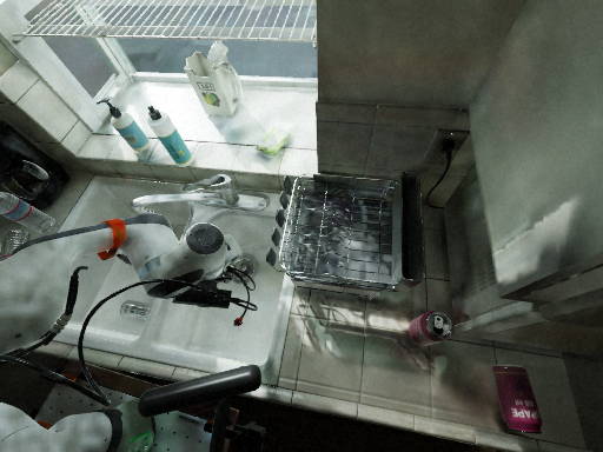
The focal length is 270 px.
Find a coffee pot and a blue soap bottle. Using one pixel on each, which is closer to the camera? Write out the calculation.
Coffee pot: at (19, 173), depth: about 89.1 cm
Blue soap bottle: at (159, 128), depth: about 76.3 cm
Comparison: 76.3 < 89.1
Answer: blue soap bottle
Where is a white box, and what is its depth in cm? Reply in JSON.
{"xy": [203, 79], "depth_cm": 88.4}
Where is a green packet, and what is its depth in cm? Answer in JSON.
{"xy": [273, 135], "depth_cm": 91.9}
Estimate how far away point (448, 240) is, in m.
0.77
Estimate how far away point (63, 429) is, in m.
0.57
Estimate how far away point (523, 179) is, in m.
0.36
